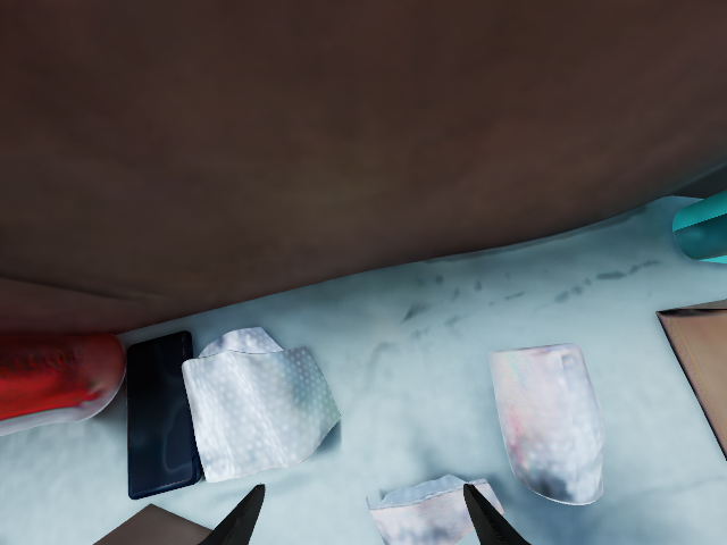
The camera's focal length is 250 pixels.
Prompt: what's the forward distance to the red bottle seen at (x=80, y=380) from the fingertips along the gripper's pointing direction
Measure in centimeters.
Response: 13.3 cm

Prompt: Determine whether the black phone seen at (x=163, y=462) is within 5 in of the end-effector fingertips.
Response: no

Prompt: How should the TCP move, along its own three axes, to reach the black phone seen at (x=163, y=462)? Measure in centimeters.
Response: left: 21.0 cm, then down: 10.7 cm, then forward: 14.4 cm

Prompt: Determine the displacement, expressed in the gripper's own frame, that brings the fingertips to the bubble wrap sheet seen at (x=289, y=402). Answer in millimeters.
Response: left: 67 mm, then down: 25 mm, then forward: 109 mm

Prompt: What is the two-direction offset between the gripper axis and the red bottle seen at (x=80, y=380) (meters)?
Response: left: 0.283 m, then down: 0.016 m

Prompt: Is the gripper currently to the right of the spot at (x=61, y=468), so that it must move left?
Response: yes

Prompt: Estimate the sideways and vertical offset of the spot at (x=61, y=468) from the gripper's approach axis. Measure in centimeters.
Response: left: 33.5 cm, then down: 12.5 cm

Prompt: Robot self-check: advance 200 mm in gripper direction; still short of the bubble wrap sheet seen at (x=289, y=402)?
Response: no

